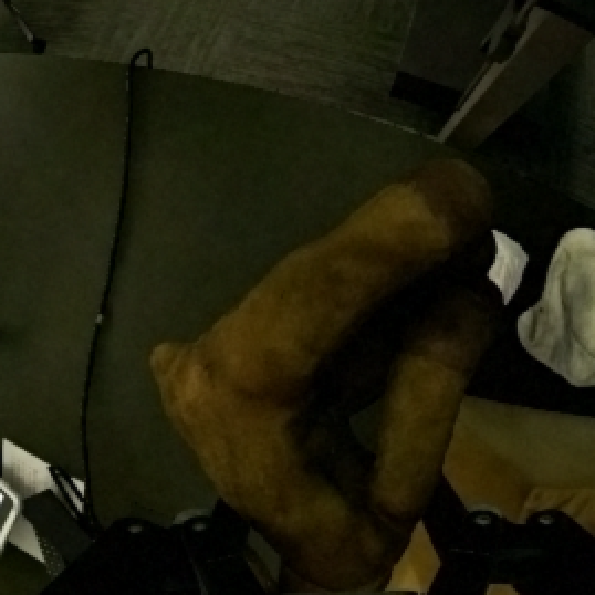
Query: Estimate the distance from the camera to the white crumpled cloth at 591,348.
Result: About 389 mm from the camera.
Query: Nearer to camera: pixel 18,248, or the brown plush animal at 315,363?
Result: Pretty sure it's the brown plush animal at 315,363.
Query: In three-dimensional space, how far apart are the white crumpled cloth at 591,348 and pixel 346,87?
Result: Around 1075 mm.
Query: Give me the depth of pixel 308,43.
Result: 1164 mm.
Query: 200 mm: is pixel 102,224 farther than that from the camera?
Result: Yep
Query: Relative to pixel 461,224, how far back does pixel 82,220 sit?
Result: 348 mm.
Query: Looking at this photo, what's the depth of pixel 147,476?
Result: It's 442 mm away.
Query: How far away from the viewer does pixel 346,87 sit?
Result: Roughly 1157 mm from the viewpoint.
